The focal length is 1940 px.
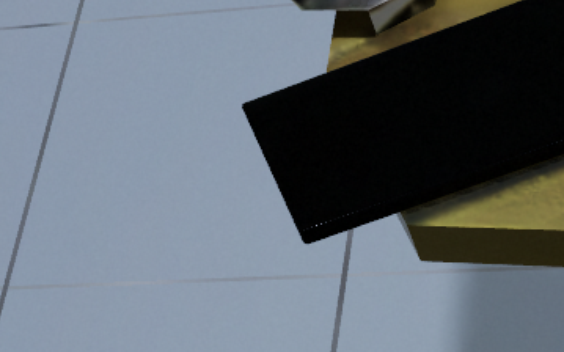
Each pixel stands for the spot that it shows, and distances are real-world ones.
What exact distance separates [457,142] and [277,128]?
78mm

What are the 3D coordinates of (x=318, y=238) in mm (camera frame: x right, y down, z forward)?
(14, 24, 761)

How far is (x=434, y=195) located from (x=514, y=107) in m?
0.048

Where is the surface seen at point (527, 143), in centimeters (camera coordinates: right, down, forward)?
(9.5, -1.3, 75.3)

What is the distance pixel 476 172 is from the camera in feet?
2.469

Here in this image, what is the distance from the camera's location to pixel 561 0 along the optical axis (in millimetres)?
793

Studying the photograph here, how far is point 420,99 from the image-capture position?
2.565 feet

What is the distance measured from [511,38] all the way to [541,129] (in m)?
0.050

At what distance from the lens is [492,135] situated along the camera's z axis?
2.495 feet

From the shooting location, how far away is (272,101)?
803 millimetres

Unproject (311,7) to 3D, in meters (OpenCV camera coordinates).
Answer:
(0.013, -0.072, 0.822)

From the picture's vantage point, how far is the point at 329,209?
76.0 cm

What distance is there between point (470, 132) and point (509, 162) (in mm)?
22

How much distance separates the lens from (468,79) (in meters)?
0.781

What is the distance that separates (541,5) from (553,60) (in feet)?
0.101

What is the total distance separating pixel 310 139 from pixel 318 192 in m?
0.028

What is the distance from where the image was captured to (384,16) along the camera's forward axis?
81.6cm

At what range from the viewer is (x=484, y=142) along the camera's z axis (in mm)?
760
